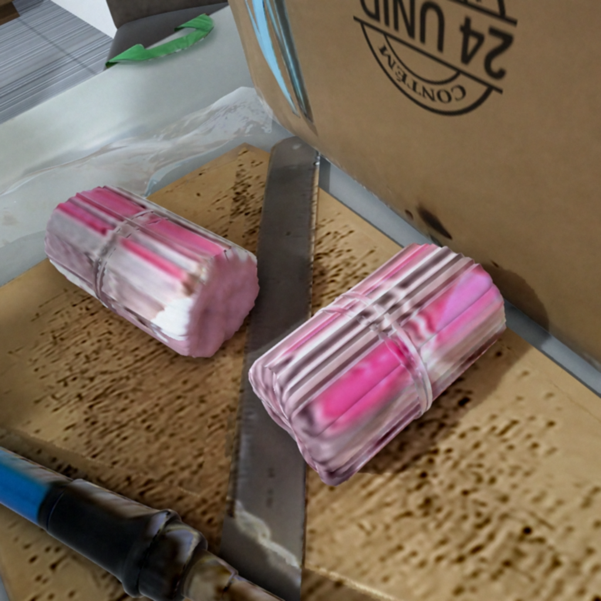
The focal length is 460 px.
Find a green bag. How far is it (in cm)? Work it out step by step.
Position in the image: (205, 26)
Edge pixels: (127, 62), (214, 22)
Size in the image = √((214 − 127)² + (62 − 22)²) = 96 px
Physical size ≈ 7.5 cm
Distance = focal length × physical size / size in the image = 460 × 7.5 / 96 = 35.9 cm
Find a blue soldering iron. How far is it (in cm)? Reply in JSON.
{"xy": [175, 573], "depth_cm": 12.8}
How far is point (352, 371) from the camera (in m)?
0.129
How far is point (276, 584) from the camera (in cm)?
14.1
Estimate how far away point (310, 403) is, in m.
0.124
